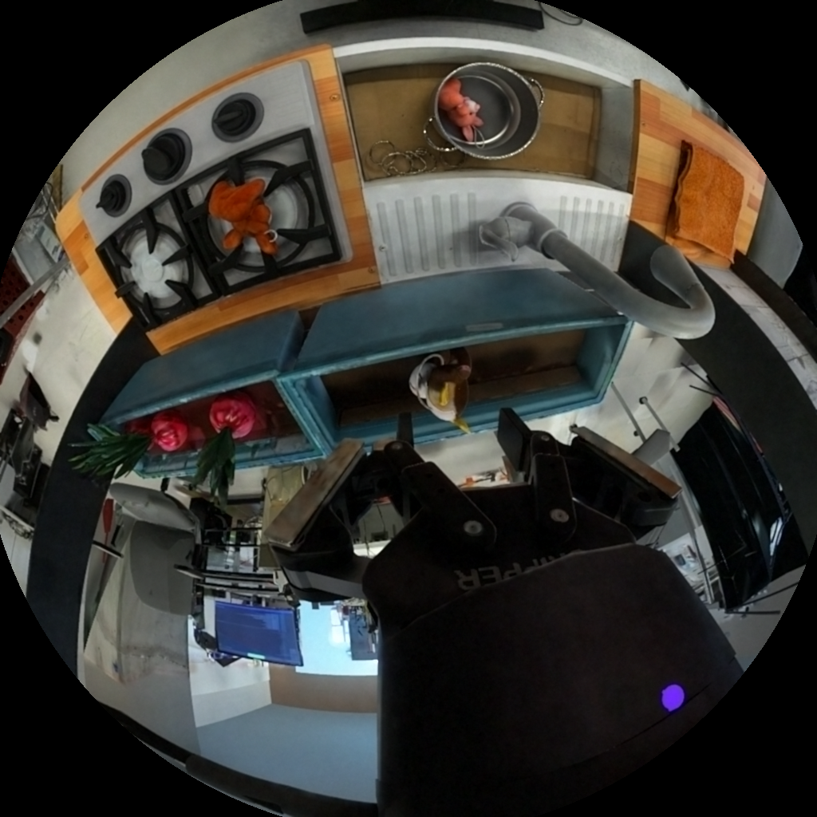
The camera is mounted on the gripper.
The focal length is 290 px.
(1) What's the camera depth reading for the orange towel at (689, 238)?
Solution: Depth: 22.0 cm.
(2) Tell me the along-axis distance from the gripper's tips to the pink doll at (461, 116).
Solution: I'd say 15.0 cm.
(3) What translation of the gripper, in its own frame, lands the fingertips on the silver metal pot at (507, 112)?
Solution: In the gripper's frame, the offset from the fingertips to the silver metal pot at (507, 112) is 9.8 cm to the right, 32.4 cm up and 17.6 cm forward.
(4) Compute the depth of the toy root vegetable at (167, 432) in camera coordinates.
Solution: It's 20.8 cm away.
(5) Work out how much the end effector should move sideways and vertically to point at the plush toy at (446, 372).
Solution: Shift 0.3 cm to the left and 2.2 cm up.
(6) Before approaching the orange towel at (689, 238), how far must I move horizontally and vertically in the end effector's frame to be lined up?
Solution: To center the orange towel at (689, 238) on the tool axis, the gripper moves 36.0 cm to the right and 20.3 cm up.
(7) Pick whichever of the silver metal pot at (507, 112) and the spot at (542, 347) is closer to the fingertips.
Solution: The spot at (542, 347), it's closer.
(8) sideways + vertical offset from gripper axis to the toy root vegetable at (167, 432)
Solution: The alignment correction needed for the toy root vegetable at (167, 432) in gripper coordinates is 24.9 cm to the left and 2.8 cm down.
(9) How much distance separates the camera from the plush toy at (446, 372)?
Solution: That's 18.6 cm.
